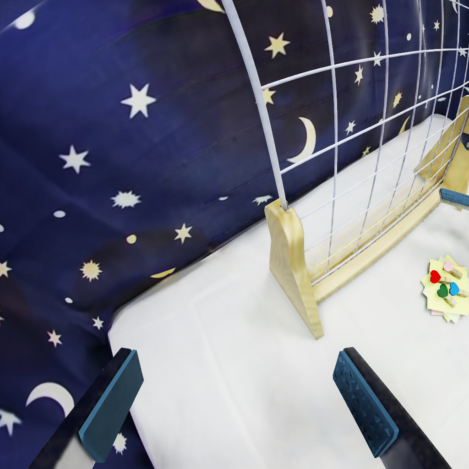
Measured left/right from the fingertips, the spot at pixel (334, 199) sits 2.9in right.
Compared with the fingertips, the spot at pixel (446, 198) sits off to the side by 10.2in right.
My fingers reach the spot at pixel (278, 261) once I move 1.6in right, 0.8in up and 5.2in forward.
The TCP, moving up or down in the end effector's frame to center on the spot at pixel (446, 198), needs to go 3.7in up.
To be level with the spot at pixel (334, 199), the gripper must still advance 3.2in.
